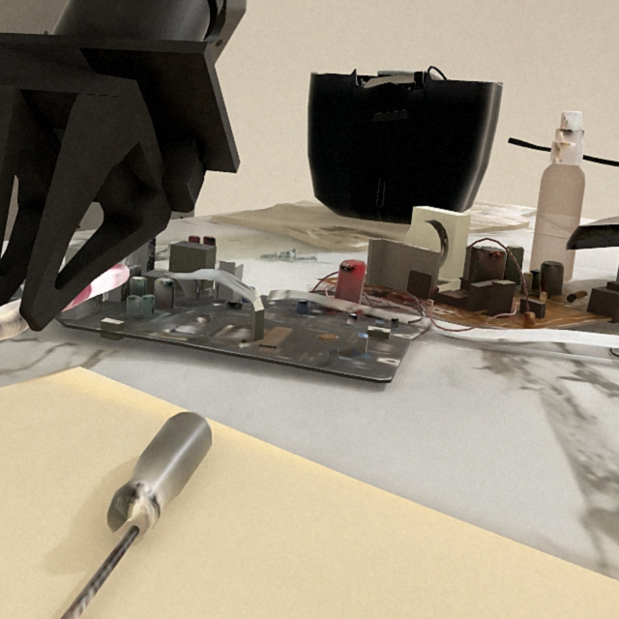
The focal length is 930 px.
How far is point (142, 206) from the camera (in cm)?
35.1
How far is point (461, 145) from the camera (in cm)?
85.8
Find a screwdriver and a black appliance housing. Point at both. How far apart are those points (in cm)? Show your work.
Screwdriver: pixel (167, 464), depth ≈ 29.8 cm
Black appliance housing: pixel (393, 169), depth ≈ 87.5 cm
Gap across the image ≈ 27.6 cm
Depth gap = 87.5 - 29.8 = 57.7 cm
Total distance = √(gap across the image² + depth gap²) = √(27.6² + 57.7²) = 64.0 cm
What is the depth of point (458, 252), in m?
0.636
